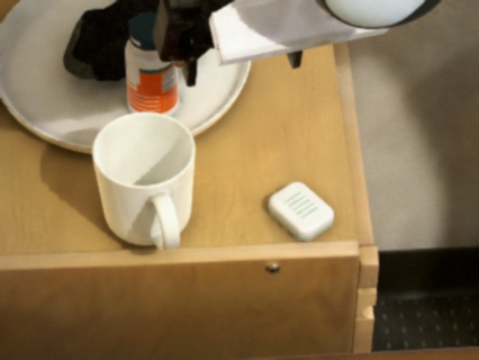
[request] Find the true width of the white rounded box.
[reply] Roughly 0.06 m.
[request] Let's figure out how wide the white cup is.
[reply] Approximately 0.09 m.
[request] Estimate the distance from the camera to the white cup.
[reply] Its depth is about 1.48 m.
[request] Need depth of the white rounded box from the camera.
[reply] Looks like 1.48 m.
